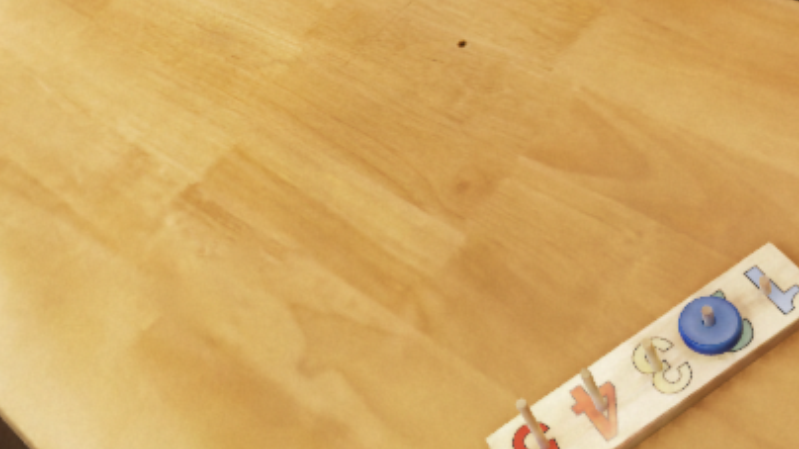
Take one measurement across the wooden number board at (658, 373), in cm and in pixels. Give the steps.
Actual size ≈ 5.6 cm
Edges: (632, 336), (685, 411)
Size in the image = √((685 − 632)² + (411 − 336)²) = 92 px
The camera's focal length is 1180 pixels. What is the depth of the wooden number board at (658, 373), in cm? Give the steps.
Depth = focal length × actual size ÷ size in the image = 1180 × 5.6 ÷ 92 = 71.8 cm
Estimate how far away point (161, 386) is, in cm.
83.1
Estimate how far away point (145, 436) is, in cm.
80.7
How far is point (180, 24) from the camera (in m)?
1.114
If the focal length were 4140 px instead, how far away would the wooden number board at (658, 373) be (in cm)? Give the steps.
Depth = focal length × actual size ÷ size in the image = 4140 × 5.6 ÷ 92 = 252.0 cm
